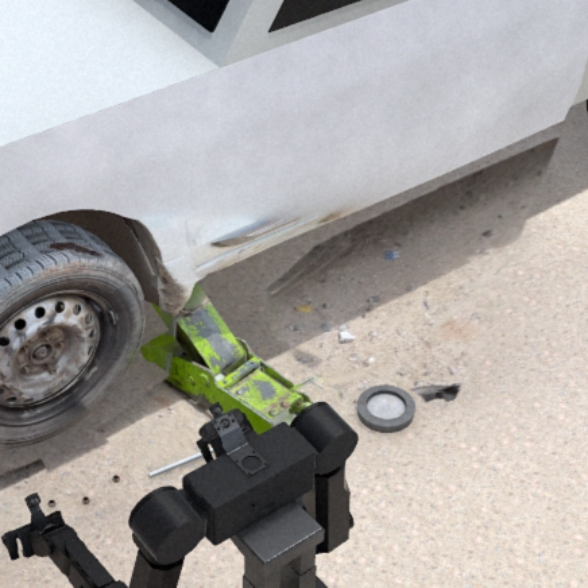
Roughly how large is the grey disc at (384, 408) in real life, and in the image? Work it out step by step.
Actual size ≈ 17.8 cm
Opposite edges: (357, 408), (415, 408)
Size in pixels = 415 − 357 = 58 px
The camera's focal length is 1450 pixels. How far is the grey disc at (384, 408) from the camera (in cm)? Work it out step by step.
Distance from the camera = focal length × actual size ÷ size in pixels = 1450 × 17.8 ÷ 58 = 445.0 cm
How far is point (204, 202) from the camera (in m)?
4.000
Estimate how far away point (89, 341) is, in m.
4.043
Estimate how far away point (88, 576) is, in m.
3.184
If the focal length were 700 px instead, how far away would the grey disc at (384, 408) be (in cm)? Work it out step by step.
Distance from the camera = focal length × actual size ÷ size in pixels = 700 × 17.8 ÷ 58 = 214.8 cm
